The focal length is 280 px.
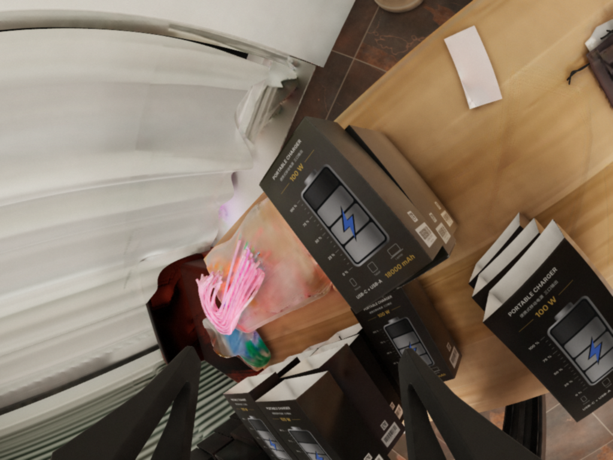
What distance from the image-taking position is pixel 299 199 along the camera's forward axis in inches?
11.16

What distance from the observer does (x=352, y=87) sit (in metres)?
1.13

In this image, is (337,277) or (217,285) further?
(217,285)

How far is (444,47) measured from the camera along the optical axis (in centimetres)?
30.3

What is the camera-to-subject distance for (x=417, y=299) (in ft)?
1.23

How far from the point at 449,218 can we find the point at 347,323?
0.937ft

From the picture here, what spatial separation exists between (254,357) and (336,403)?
1.320 feet

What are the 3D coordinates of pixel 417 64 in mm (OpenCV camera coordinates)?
(164, -243, 335)

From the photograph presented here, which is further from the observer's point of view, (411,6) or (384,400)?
(411,6)

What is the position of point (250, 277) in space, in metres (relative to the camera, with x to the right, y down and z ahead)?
(-0.114, 0.096, 0.549)

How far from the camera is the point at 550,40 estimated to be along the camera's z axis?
0.666 feet

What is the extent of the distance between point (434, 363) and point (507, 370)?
0.15m

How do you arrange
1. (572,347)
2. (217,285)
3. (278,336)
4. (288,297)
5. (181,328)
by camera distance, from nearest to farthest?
(572,347), (288,297), (217,285), (278,336), (181,328)

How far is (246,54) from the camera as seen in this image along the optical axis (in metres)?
1.34

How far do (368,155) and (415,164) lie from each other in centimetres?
13.0

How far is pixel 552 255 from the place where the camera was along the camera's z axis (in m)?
0.15

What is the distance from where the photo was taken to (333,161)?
9.83 inches

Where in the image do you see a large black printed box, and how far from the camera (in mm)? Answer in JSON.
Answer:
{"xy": [298, 418], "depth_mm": 278}
